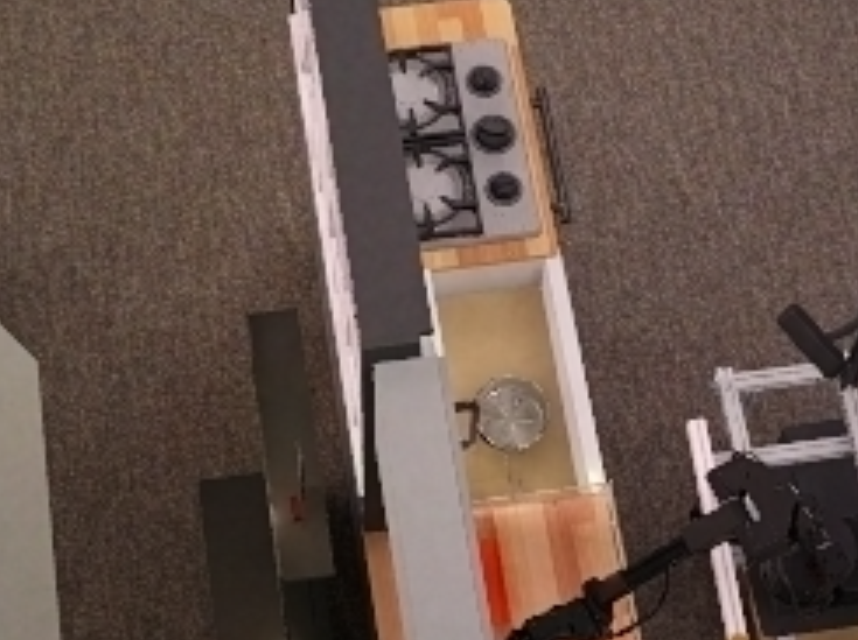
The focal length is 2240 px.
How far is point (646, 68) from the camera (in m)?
3.49
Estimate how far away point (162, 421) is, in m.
3.23
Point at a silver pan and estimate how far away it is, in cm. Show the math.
Pixel: (513, 407)
Edge pixels: (483, 385), (538, 440)
Size in pixels = √((538 − 483)² + (440 − 385)²) = 78 px
Real size ≈ 9.6 cm
Depth = focal length × real size / size in pixels = 2240 × 9.6 / 78 = 275.7 cm
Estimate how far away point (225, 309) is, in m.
3.30
